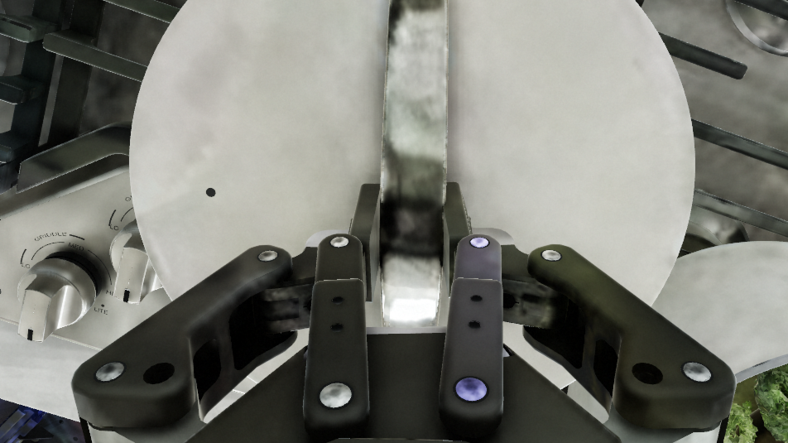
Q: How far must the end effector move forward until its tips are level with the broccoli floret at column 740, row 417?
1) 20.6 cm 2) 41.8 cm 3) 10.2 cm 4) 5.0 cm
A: 4) 5.0 cm
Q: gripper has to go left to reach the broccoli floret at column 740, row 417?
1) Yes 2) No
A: 2) No
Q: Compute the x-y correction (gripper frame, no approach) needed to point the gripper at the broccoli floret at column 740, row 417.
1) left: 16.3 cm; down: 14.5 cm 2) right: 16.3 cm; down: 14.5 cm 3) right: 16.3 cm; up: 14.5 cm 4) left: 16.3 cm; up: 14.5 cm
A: 2) right: 16.3 cm; down: 14.5 cm
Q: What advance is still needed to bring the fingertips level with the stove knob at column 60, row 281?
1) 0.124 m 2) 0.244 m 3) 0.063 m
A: 1) 0.124 m
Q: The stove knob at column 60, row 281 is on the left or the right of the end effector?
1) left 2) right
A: 1) left
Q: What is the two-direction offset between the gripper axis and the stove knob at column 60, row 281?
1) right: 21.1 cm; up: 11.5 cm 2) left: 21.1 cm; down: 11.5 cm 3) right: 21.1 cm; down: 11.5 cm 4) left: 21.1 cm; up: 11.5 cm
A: 2) left: 21.1 cm; down: 11.5 cm
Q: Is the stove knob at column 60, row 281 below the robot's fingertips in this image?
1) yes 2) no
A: 1) yes
